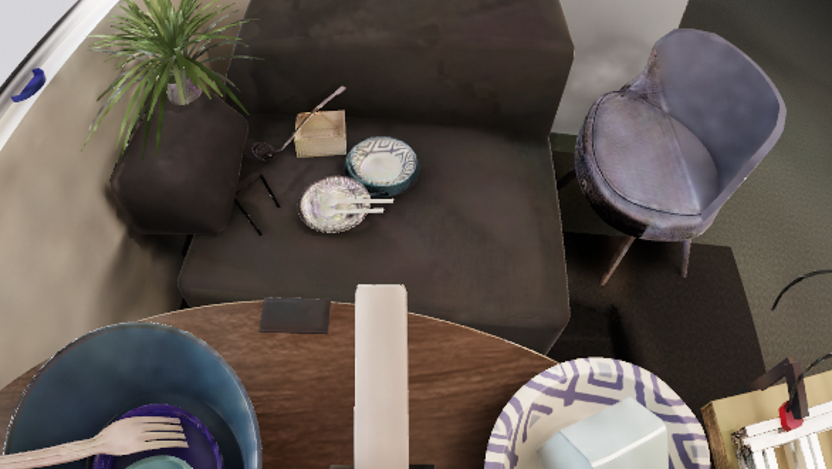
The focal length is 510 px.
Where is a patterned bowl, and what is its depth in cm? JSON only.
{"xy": [334, 186], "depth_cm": 128.6}
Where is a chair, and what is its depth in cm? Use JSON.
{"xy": [720, 111], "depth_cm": 133.7}
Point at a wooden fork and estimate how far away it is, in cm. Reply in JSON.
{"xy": [128, 437], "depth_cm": 27.0}
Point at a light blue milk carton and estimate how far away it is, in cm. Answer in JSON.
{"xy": [575, 462], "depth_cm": 24.9}
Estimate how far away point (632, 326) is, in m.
1.572
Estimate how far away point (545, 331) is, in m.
1.153
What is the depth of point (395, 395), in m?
0.097
